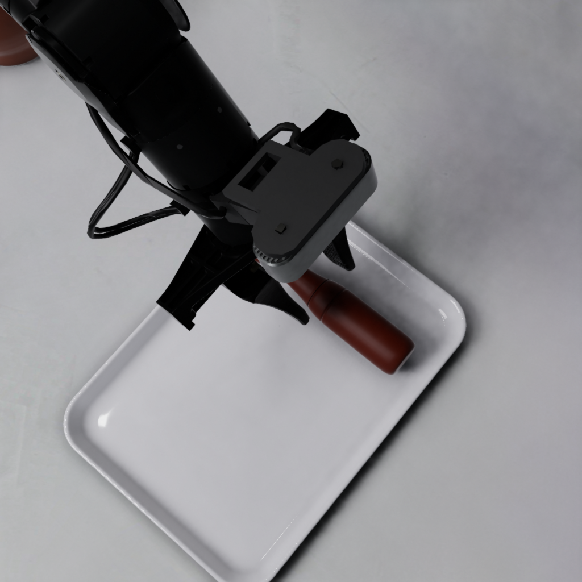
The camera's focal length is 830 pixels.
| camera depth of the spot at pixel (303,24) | 698 mm. |
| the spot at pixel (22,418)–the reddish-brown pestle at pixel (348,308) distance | 252 mm. |
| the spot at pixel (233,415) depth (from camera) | 596 mm. |
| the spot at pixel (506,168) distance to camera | 651 mm. |
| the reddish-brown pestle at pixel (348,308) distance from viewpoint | 584 mm. |
